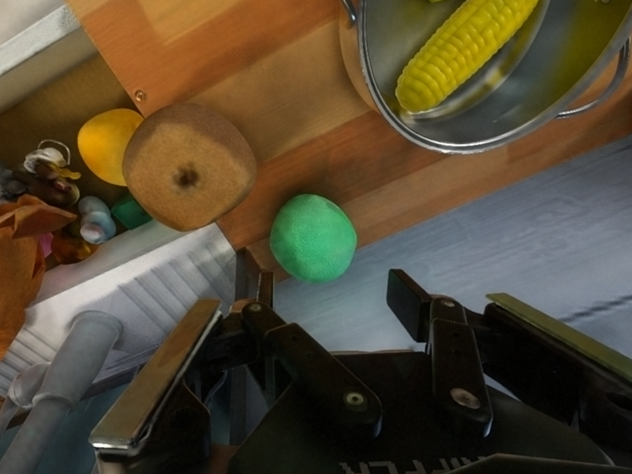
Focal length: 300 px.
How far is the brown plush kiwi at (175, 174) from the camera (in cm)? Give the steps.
True size ≈ 7.0 cm
Opposite edges: (140, 204), (234, 126)
Size in the image = sqrt((234 - 140)^2 + (204 - 126)^2) = 122 px
Depth = focal length * true size / size in the image = 300 * 7.0 / 122 = 17.2 cm
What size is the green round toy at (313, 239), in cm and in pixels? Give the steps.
True size ≈ 6.2 cm
Opposite edges: (274, 220), (351, 258)
Size in the image = sqrt((351 - 274)^2 + (258 - 220)^2) = 86 px
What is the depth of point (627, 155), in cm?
22.2
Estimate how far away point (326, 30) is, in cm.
18.2
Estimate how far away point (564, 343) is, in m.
0.093
